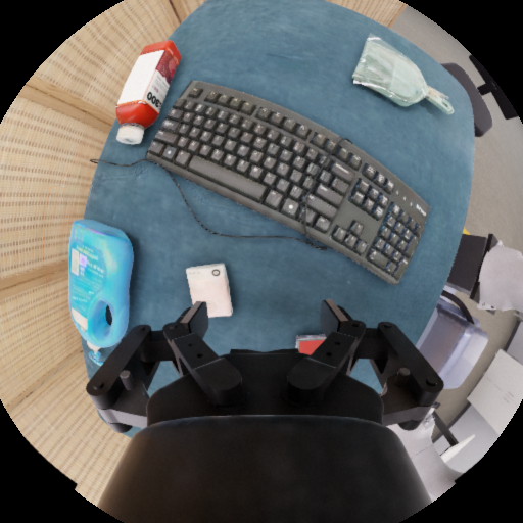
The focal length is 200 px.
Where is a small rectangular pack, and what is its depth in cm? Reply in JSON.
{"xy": [215, 278], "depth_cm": 26.4}
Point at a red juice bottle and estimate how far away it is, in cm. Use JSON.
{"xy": [160, 61], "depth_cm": 17.1}
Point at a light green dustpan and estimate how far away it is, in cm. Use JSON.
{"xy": [385, 80], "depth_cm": 19.5}
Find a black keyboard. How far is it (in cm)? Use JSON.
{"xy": [245, 168], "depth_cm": 23.9}
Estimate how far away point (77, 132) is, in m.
0.318
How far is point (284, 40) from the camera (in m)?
0.205
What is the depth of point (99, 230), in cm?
22.6
